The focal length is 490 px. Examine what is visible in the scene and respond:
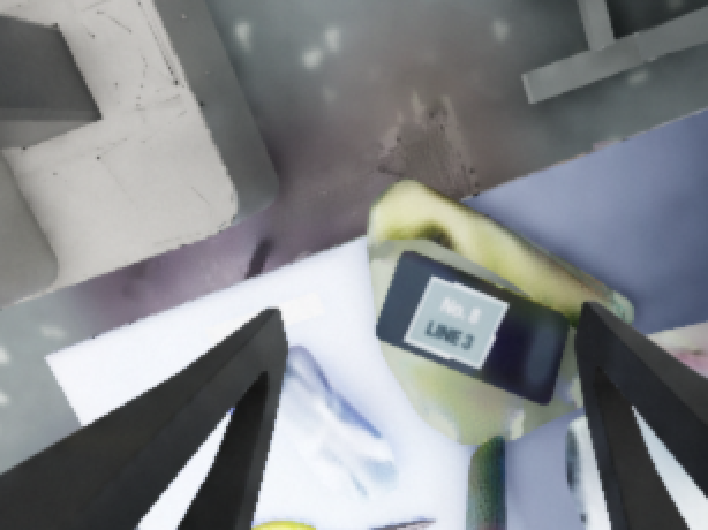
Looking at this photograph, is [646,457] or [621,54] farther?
[621,54]

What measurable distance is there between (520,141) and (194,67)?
52.4cm

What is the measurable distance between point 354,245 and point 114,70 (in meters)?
0.460

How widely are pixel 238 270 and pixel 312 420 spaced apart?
60.9cm

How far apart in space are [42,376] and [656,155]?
118.2 centimetres

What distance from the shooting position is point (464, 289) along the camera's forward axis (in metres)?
0.364

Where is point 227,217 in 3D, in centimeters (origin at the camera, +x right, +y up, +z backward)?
(-16.1, 6.7, -68.9)

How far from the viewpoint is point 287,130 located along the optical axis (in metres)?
0.877

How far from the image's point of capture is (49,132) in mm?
658

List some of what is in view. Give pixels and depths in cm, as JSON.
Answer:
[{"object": "black phone", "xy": [430, 303], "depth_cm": 37.4}, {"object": "marker", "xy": [487, 503], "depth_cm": 41.4}]

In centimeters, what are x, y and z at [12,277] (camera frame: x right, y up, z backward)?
(-41.2, -1.2, -67.2)

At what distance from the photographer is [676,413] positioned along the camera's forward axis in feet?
0.214

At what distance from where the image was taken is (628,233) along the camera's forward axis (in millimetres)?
353

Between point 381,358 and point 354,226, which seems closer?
point 381,358

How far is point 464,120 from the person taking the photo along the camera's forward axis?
2.697 ft

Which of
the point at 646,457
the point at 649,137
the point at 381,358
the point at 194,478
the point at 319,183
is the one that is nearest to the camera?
the point at 646,457

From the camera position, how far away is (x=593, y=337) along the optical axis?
0.097m

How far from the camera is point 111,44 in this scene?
25.41 inches
